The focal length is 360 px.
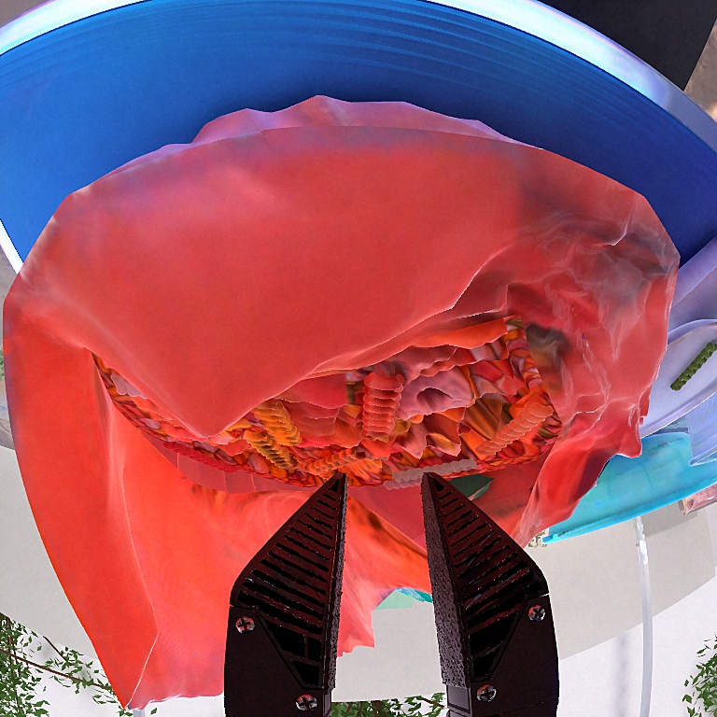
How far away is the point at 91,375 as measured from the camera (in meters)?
0.085

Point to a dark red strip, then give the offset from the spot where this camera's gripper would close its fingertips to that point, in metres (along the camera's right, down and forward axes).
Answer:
(166, 444), offset (-0.126, 0.013, 0.075)

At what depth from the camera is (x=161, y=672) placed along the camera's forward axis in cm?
7.4

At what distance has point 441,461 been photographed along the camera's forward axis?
22.1 centimetres

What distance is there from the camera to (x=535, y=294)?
0.274 ft

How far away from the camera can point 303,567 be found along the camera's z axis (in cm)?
8.1

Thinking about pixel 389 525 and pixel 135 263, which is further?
pixel 389 525

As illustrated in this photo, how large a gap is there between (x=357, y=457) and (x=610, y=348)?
13.4cm

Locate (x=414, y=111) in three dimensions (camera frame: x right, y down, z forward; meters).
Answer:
(0.013, -0.057, 0.067)

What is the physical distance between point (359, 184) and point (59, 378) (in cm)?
8.6

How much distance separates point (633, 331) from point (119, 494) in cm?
18.8

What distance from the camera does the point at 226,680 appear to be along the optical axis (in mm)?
55

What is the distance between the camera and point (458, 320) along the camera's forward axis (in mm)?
91

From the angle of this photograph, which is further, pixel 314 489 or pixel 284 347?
pixel 314 489

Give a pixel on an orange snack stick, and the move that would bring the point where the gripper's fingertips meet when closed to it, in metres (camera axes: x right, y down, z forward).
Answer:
(504, 435), offset (0.064, -0.001, 0.050)

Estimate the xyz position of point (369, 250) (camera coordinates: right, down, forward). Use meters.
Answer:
(0.002, -0.016, 0.053)

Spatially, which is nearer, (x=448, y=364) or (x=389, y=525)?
(x=448, y=364)

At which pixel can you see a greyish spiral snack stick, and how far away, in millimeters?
(442, 470), 212 millimeters

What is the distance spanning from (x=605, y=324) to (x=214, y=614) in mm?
197

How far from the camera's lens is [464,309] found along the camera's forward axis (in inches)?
3.24

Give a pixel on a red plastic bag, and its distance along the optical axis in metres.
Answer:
(143, 550), 0.107 metres
